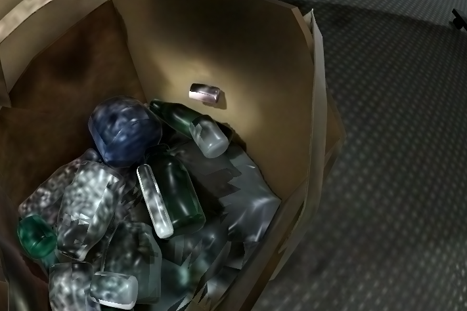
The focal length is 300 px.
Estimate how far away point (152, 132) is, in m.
0.27
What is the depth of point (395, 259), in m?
0.48
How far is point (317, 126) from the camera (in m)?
0.15
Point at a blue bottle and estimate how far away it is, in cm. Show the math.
Position in the image: (135, 130)
Endpoints: (97, 148), (148, 108)
Apparent size = sqrt((148 - 97)^2 + (148 - 108)^2) = 65 px
True size: about 5.8 cm
Distance = focal length * true size / apparent size = 300 * 5.8 / 65 = 26.8 cm
